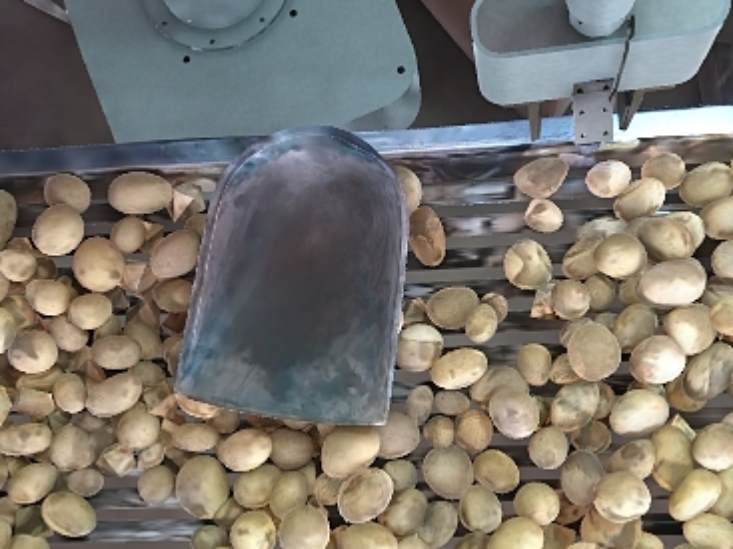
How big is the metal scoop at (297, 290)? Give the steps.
Real span ≈ 25.5 cm
Endpoints: (278, 418), (323, 125)
Apparent span = √((323 − 278)² + (418 − 125)²) = 296 px
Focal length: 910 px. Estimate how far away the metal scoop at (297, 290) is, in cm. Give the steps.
Distance from the camera = focal length × real span ÷ apparent span = 910 × 25.5 ÷ 296 = 78.4 cm
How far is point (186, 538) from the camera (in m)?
0.86
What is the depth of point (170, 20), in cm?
146.7
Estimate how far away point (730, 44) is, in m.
1.59
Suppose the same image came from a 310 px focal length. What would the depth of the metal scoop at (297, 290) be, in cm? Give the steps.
Distance from the camera = focal length × real span ÷ apparent span = 310 × 25.5 ÷ 296 = 26.7 cm
